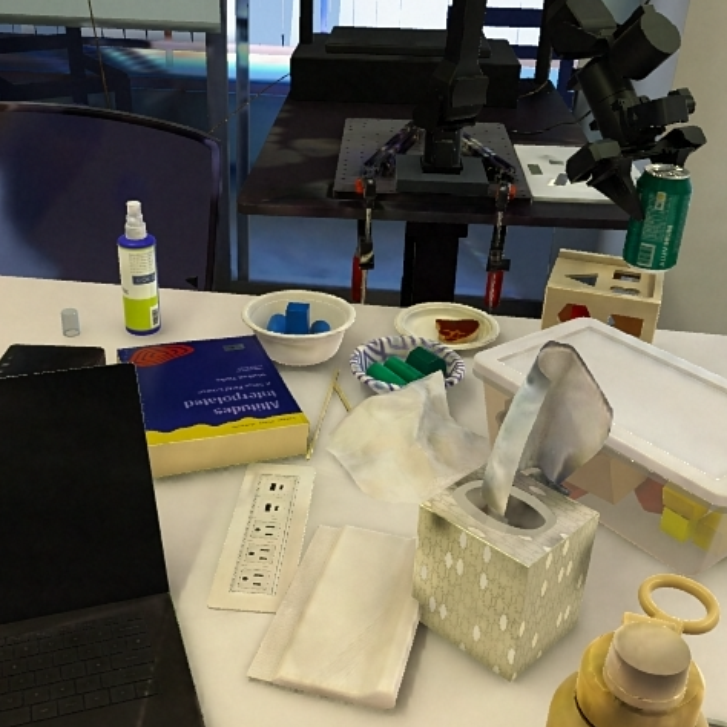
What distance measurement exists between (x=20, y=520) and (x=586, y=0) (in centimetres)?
90.4

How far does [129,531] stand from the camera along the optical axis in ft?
2.856

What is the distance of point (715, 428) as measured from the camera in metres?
0.961

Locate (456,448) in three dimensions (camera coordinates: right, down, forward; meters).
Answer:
(0.107, 0.099, 1.105)

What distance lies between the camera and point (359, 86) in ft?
6.663

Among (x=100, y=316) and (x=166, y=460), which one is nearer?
(x=166, y=460)

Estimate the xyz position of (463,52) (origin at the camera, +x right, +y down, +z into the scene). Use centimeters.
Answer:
(14.5, -44.7, 139.8)

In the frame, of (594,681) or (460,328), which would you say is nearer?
(594,681)

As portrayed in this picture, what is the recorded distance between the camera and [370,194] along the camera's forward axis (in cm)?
139.8

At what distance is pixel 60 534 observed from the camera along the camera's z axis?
853 mm

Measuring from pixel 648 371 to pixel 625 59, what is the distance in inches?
14.71

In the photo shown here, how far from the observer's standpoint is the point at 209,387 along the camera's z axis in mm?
1147

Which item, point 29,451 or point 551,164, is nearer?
point 29,451

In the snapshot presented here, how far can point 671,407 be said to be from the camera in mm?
997

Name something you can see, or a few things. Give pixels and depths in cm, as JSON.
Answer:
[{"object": "green soda can", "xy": [669, 183], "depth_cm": 113.1}, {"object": "blue spray bottle", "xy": [138, 287], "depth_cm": 132.2}, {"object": "crumpled paper towel", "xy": [398, 428], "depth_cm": 111.0}, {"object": "tissue box", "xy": [473, 571], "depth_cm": 79.7}]

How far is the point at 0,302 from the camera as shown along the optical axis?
1.439 metres

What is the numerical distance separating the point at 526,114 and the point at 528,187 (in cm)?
54.9

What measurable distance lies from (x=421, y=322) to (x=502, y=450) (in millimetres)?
628
